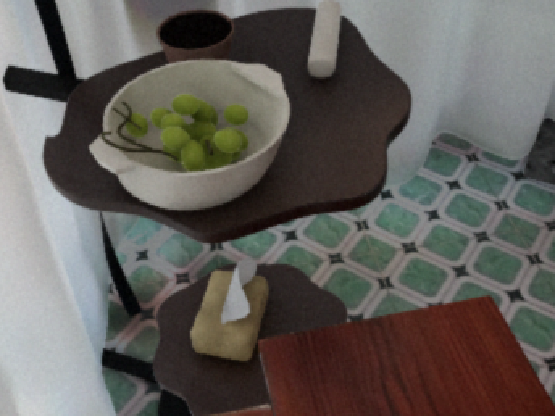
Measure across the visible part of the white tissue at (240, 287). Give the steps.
Real size ≈ 8.9 cm
Endpoints: (236, 319), (245, 258)
Size in the image = √((245 − 236)² + (319 − 258)²) = 62 px
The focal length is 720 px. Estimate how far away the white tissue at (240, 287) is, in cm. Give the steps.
Distance = focal length × real size ÷ size in the image = 720 × 8.9 ÷ 62 = 103.4 cm
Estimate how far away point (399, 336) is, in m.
0.704
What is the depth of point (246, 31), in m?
0.879
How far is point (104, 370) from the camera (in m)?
1.272
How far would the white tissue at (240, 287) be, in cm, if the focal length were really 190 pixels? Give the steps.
Distance = focal length × real size ÷ size in the image = 190 × 8.9 ÷ 62 = 27.3 cm
